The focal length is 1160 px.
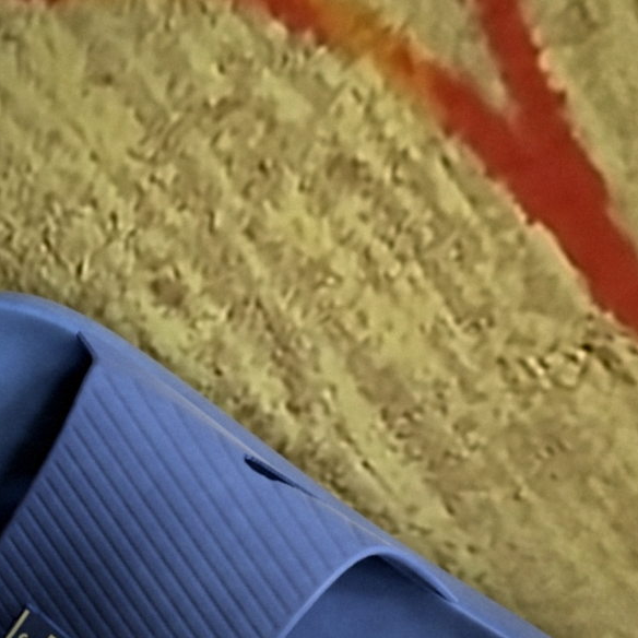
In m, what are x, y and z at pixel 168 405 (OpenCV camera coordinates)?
(-0.043, 0.025, 0.330)

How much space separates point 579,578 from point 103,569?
170 mm

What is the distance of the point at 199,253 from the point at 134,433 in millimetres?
72

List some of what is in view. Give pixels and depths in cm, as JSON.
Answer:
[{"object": "blue sandal", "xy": [106, 592], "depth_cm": 31.0}]

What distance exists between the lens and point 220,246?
14.47 inches

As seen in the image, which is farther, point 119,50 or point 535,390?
point 535,390

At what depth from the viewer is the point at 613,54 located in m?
0.37

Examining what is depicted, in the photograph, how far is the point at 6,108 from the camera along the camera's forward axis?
0.35 metres

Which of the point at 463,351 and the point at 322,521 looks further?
the point at 463,351

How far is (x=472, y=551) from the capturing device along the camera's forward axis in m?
0.39

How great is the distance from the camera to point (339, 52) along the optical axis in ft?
1.19

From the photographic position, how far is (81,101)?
35.7cm

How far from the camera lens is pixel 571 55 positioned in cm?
36.8

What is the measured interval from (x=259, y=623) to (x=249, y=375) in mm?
97

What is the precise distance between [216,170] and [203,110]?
0.02 metres

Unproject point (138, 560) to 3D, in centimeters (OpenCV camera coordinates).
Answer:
(-4.9, 6.5, 30.8)

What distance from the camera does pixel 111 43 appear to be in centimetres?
35.5
